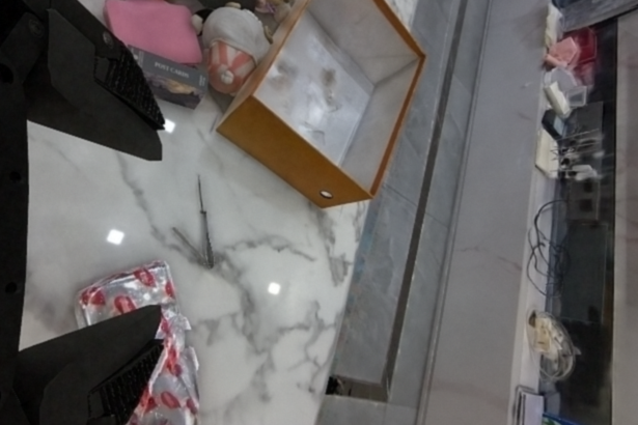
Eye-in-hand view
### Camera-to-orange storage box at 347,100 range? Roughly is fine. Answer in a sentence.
The orange storage box at 347,100 appears at a camera distance of 22 inches.

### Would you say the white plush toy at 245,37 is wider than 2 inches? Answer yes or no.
Yes

